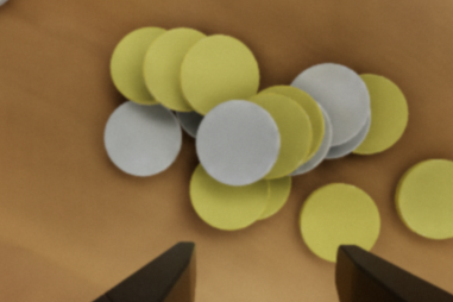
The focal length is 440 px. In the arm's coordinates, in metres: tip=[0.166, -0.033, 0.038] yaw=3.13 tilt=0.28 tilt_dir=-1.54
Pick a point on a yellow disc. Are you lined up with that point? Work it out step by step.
Yellow disc: pixel (442, 211)
Where the gripper would land: (255, 228)
Error right in the picture ≈ 0.066 m
Error up in the picture ≈ 0.008 m
Picture right, in the arm's axes = (cos(yaw), sin(yaw)) = (cos(3.13), sin(3.13)) = (-1.000, 0.012)
Picture up, in the arm's axes = (-sin(yaw), cos(yaw)) = (-0.012, -1.000)
Move = error right * picture right + error up * picture up = 0.066 * (-1.000, 0.012) + 0.008 * (-0.012, -1.000) = (-0.066, -0.007) m
Goal = tip + move = (0.166, -0.033) + (-0.066, -0.007) = (0.100, -0.040) m
Length of the move = sqrt((-0.066)^2 + (-0.007)^2) = 0.066 m
Lined up (within 0.02 m)? 0.066 >= 0.02, so no
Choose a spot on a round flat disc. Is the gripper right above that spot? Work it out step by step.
Round flat disc: pixel (139, 127)
Where the gripper would land: (255, 228)
Error right in the picture ≈ -0.042 m
Error up in the picture ≈ 0.037 m
Picture right, in the arm's axes = (cos(yaw), sin(yaw)) = (cos(3.13), sin(3.13)) = (-1.000, 0.012)
Picture up, in the arm's axes = (-sin(yaw), cos(yaw)) = (-0.012, -1.000)
Move = error right * picture right + error up * picture up = -0.042 * (-1.000, 0.012) + 0.037 * (-0.012, -1.000) = (0.042, -0.038) m
Goal = tip + move = (0.166, -0.033) + (0.042, -0.038) = (0.208, -0.071) m
Length of the move = sqrt(0.042^2 + (-0.038)^2) = 0.057 m
Lined up (within 0.02 m)? 0.057 >= 0.02, so no
